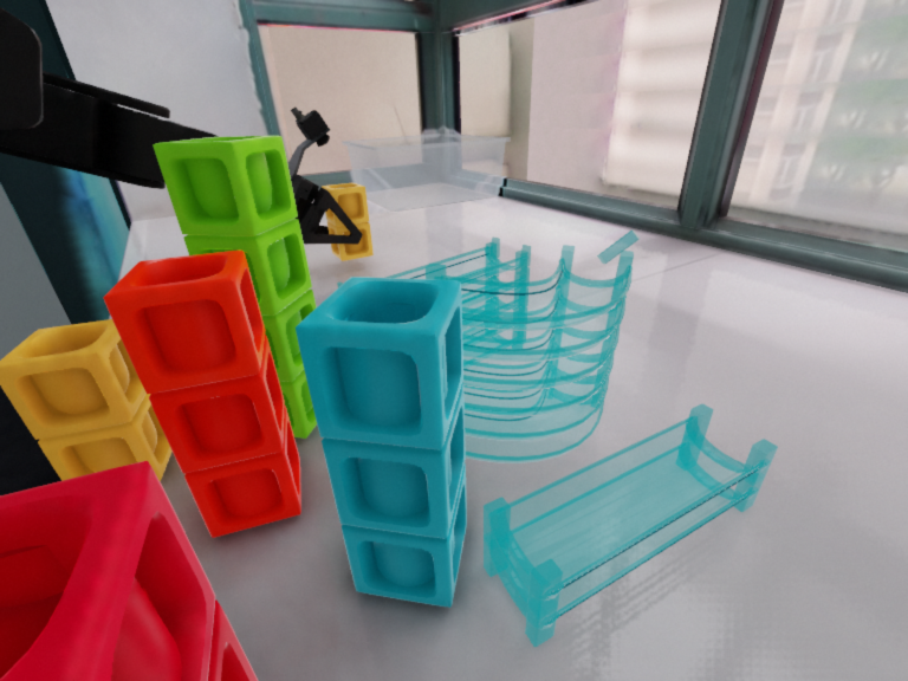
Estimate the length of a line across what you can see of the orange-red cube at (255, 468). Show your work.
True size ≈ 6.4 cm
Edge pixels: (189, 487), (300, 457)
Size in the image = √((300 - 189)² + (487 - 457)²) = 115 px
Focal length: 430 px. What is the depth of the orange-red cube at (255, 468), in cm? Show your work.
Distance = focal length · true size / size in the image = 430 · 6.4 / 115 = 23.9 cm
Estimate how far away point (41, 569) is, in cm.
7.6
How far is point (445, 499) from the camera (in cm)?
15.4
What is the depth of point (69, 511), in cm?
7.3
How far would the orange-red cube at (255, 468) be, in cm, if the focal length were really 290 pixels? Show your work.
Distance = focal length · true size / size in the image = 290 · 6.4 / 115 = 16.1 cm
